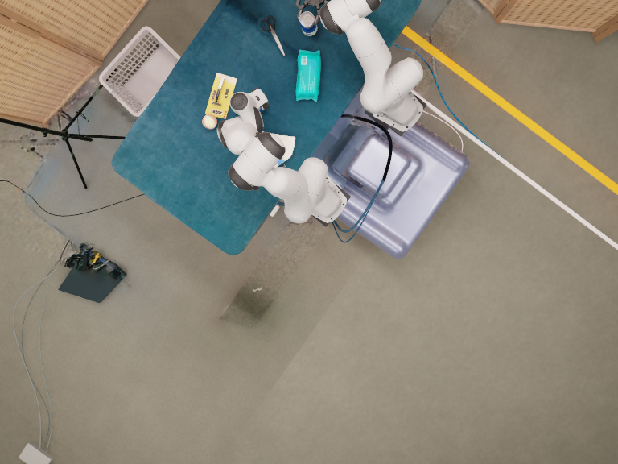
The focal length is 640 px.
The Euclidean distance from the yellow razor package at <219, 105> to the surface at <355, 60> measures 0.62 m.
The camera is separated from the yellow razor package at <219, 105> by 2.76 m.
The distance from the camera to the white basket at <165, 63> comes out to 3.51 m.
Along the viewing axis, the dark grey box at <100, 284> lies beyond the surface at <355, 60> by 0.88 m.
The z-distance from the camera to the black tripod at <65, 138> is 3.20 m.
When the surface at <243, 58> and the surface at <138, 74> are compared by camera distance, the farther is the surface at <138, 74>.
